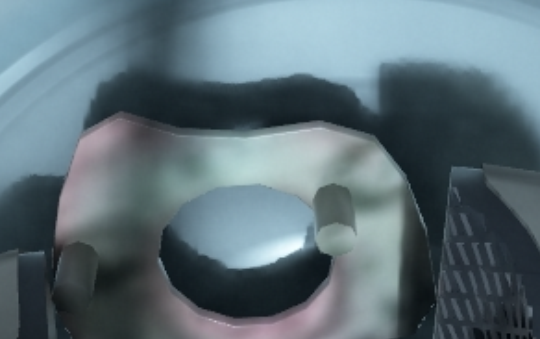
The spot at pixel (x=348, y=175) is at a depth of 4.8 inches.
Seen from the camera, the grey ring plate at (x=389, y=291) lies at a depth of 5.1 inches.
In camera coordinates, the spot at pixel (x=196, y=312) has a depth of 5.2 inches.
The spot at pixel (x=533, y=119) sits 5.6 inches from the camera.
The spot at pixel (x=10, y=143) sits 5.6 inches from the camera.
Measured point to point, the spot at pixel (x=10, y=143) and the grey ring plate at (x=389, y=291) are 1.8 inches apart.
